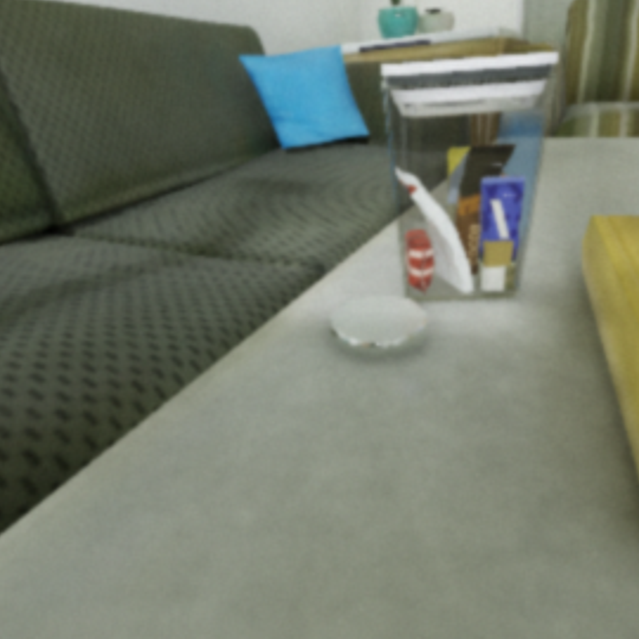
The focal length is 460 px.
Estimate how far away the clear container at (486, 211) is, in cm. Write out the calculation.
Real size ≈ 15.0 cm
Edges: (468, 81), (477, 300)
Size in the image = √((477 - 468)² + (300 - 81)²) = 219 px
Distance = focal length × real size / size in the image = 460 × 15.0 / 219 = 31.5 cm
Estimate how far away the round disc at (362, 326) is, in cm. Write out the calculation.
Real size ≈ 6.3 cm
Edges: (328, 326), (427, 326)
Size in the image = 427 - 328 = 99 px
Distance = focal length × real size / size in the image = 460 × 6.3 / 99 = 29.3 cm
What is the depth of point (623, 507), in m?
0.178
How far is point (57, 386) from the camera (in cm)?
32.7
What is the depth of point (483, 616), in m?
0.146
